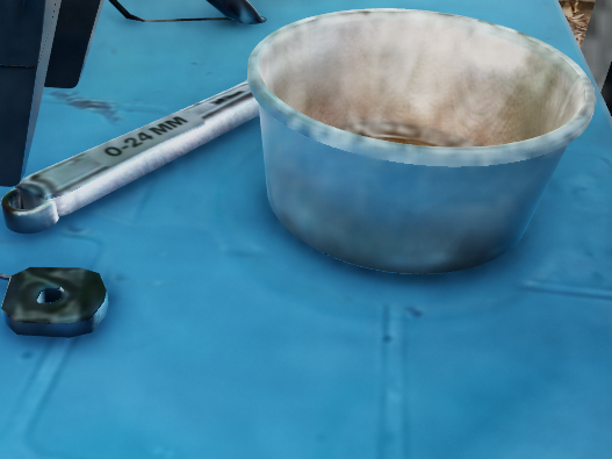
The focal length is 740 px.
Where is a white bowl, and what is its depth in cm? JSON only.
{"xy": [359, 173], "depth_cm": 21.5}
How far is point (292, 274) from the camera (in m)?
0.239
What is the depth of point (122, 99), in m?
0.334
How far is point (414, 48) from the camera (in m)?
0.288
